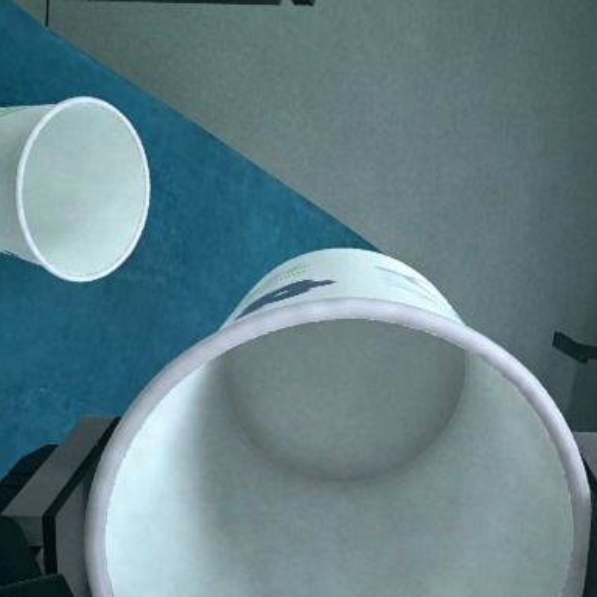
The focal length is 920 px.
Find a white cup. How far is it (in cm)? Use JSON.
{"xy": [81, 178], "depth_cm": 40.6}
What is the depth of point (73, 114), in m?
0.38
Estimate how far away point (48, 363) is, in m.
0.47
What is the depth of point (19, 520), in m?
0.11
